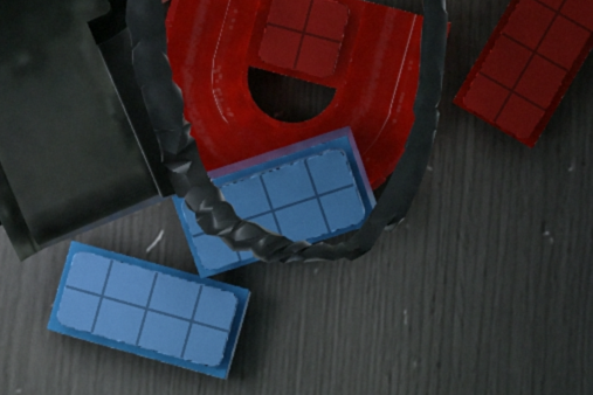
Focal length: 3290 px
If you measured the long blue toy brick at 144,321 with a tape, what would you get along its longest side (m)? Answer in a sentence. The object referred to as the long blue toy brick at 144,321 is roughly 0.06 metres long.
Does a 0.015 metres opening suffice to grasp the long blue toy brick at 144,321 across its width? No.
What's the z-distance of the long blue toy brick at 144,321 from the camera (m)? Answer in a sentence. From the viewpoint of this photo, the long blue toy brick at 144,321 is 1.13 metres away.
